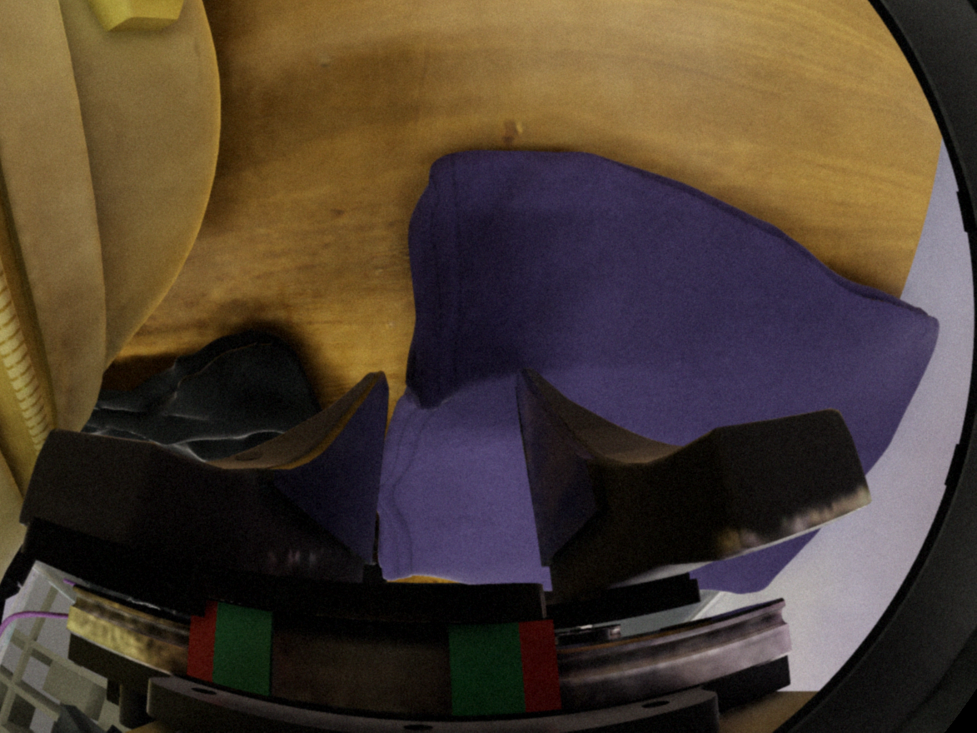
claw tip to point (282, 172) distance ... 0.091 meters
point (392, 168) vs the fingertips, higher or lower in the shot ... higher
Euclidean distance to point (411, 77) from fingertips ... 0.096 meters
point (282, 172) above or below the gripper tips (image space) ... above
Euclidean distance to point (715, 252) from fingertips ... 0.096 meters
